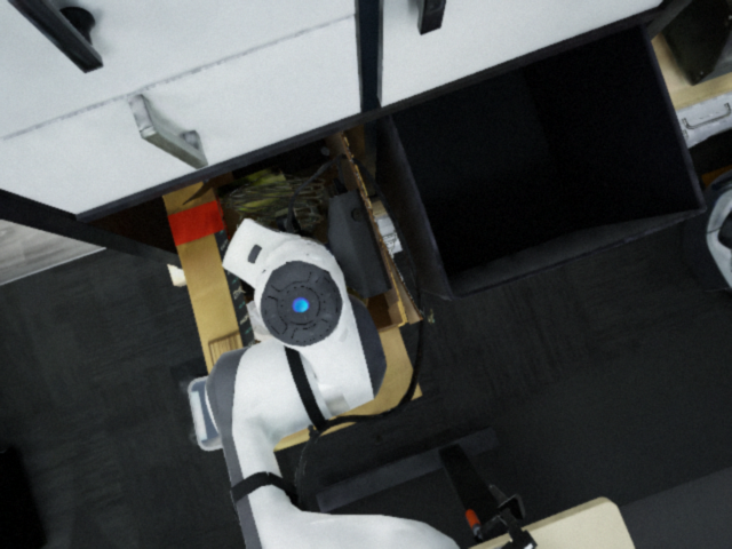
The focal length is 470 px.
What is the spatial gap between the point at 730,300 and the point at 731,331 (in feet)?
0.37

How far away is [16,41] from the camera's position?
264mm

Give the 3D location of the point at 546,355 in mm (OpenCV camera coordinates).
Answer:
(661, 296, 1717)

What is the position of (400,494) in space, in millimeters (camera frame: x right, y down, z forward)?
(125, 790, 1678)

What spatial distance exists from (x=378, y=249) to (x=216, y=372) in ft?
0.79

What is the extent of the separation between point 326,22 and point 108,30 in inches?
5.74

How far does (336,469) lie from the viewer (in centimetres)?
169.0

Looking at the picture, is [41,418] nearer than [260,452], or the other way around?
[260,452]

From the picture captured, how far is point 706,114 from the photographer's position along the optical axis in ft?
3.55

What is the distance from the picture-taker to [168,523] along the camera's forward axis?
5.517 feet

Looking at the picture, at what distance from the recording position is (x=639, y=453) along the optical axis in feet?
5.50

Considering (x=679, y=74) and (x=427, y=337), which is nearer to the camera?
(x=679, y=74)

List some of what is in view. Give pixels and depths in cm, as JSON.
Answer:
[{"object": "counter drawer", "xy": [725, 102], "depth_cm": 101.5}, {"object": "coil", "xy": [272, 209], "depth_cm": 81.8}]

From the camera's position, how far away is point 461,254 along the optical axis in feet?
2.81

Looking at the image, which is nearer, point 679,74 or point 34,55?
point 34,55

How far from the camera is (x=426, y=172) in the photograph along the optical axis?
85.4 centimetres

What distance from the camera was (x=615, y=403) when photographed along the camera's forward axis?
1696mm

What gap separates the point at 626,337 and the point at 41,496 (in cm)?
220.9
